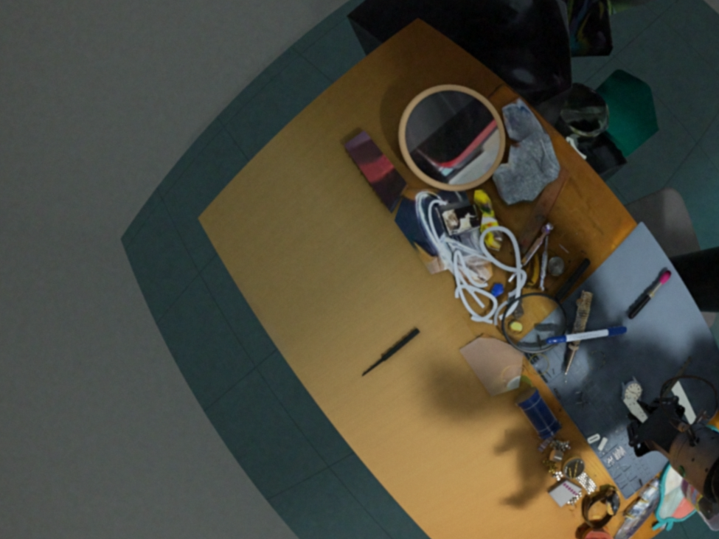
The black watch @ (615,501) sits 36 cm from the camera.
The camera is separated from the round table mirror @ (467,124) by 46 cm.
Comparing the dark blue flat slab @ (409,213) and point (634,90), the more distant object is point (634,90).
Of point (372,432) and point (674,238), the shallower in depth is point (372,432).
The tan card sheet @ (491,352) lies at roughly 47 cm from the camera.
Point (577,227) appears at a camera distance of 44 cm.
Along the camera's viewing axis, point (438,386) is 49 cm out.
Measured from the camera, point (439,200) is 50 cm away.
